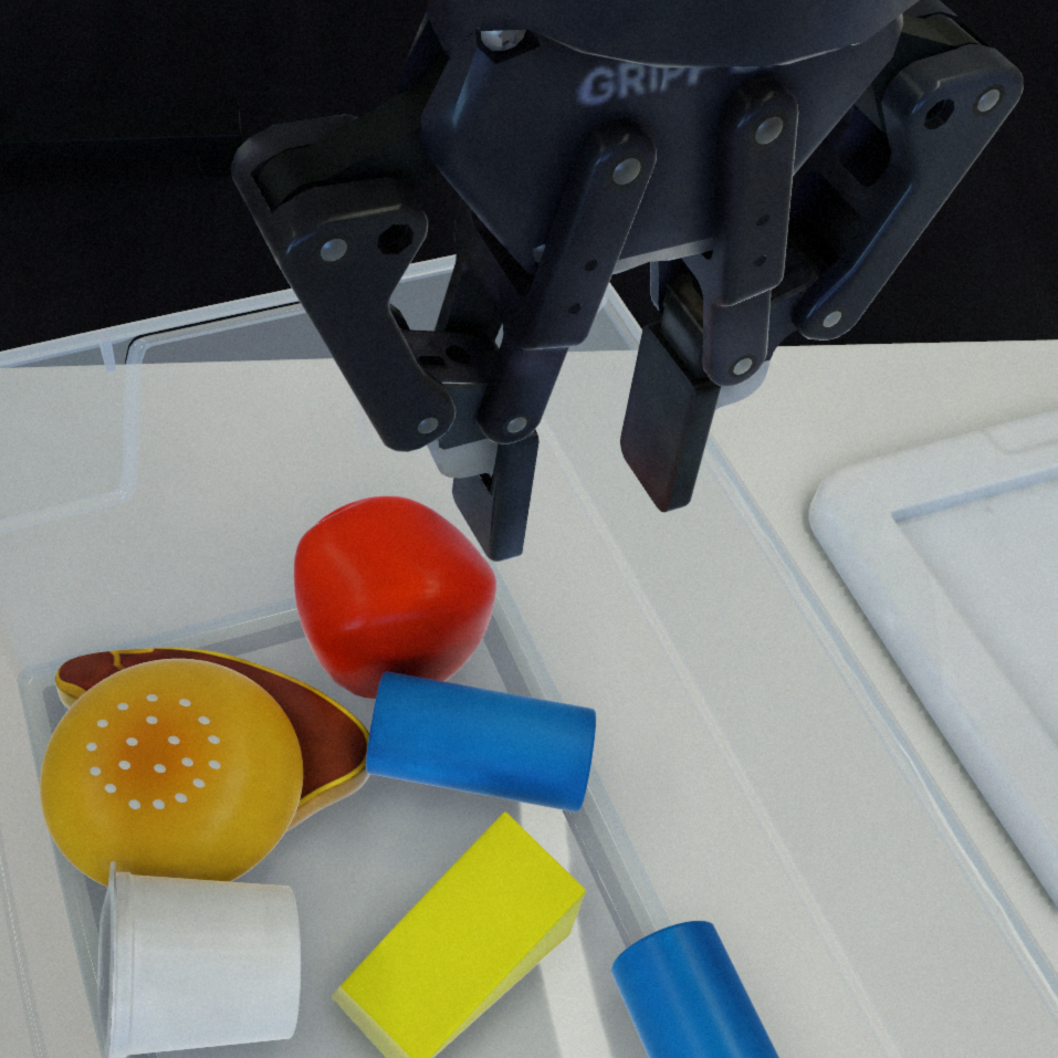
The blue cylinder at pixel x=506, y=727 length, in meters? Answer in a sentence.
The span of the blue cylinder at pixel x=506, y=727 along its longest direction is 0.060 metres.
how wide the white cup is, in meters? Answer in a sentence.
The white cup measures 0.048 metres across.
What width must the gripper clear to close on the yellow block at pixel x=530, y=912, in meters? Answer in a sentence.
Width-wise, the yellow block at pixel x=530, y=912 comes in at 0.032 metres.
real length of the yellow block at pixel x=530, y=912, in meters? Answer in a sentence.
The object referred to as the yellow block at pixel x=530, y=912 is roughly 0.062 metres long.
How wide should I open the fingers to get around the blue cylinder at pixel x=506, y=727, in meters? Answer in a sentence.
The blue cylinder at pixel x=506, y=727 has a width of 0.029 metres.
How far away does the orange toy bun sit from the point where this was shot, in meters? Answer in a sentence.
From the lens, the orange toy bun is about 0.398 metres away.
